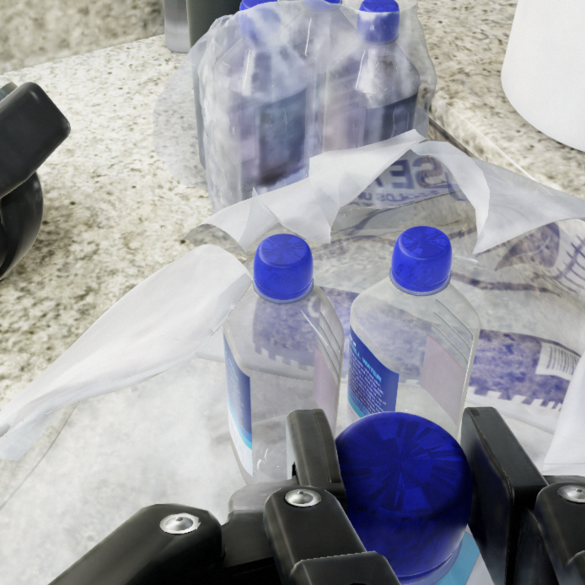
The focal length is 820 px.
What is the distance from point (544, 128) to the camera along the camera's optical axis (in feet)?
1.995

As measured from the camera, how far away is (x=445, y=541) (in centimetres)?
14.9

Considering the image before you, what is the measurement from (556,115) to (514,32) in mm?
78

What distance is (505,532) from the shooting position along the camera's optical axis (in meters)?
0.132

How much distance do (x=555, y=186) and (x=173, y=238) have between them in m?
0.313

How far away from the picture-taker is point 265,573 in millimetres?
112

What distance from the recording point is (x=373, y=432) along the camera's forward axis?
0.158 meters

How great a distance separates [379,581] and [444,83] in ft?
2.022

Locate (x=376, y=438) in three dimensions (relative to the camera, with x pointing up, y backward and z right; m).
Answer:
(-0.029, -0.157, 0.016)

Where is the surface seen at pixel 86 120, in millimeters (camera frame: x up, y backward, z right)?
(169, -835, -205)

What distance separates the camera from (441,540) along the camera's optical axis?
148 mm

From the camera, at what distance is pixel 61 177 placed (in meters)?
0.766

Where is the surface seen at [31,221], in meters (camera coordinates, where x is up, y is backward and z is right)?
(0.051, -0.602, -0.190)

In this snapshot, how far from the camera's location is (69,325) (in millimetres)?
628

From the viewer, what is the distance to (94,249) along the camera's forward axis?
693mm

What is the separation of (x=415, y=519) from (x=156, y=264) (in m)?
0.557
